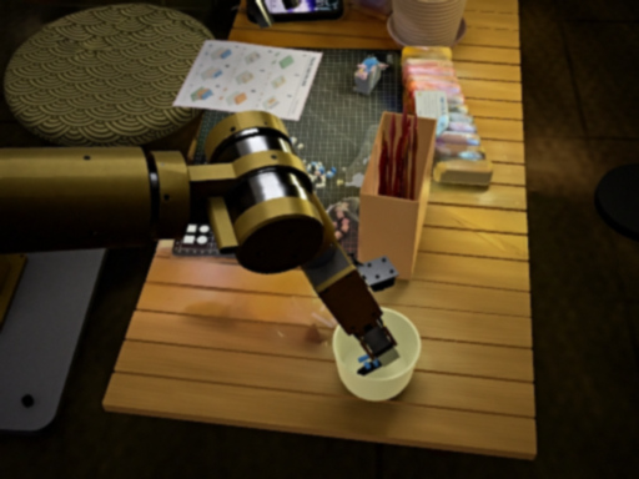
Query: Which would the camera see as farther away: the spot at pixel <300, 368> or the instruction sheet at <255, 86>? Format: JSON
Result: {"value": "instruction sheet at <255, 86>"}
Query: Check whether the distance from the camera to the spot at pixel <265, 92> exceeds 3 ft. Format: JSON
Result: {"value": true}
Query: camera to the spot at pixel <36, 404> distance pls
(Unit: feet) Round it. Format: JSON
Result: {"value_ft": 4}
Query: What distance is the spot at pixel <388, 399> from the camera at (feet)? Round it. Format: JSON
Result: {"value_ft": 3}
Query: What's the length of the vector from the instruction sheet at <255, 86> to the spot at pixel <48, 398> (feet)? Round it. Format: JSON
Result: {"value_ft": 2}
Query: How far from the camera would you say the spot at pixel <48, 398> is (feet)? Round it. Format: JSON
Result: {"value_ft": 4}
